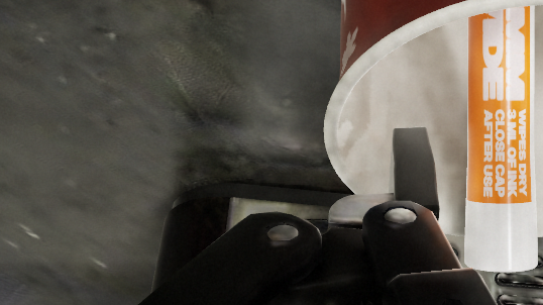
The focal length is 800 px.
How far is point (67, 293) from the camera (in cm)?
47.7
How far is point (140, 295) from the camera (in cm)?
47.7
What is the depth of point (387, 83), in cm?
22.9
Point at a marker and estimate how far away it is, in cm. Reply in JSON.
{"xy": [489, 110], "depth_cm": 20.0}
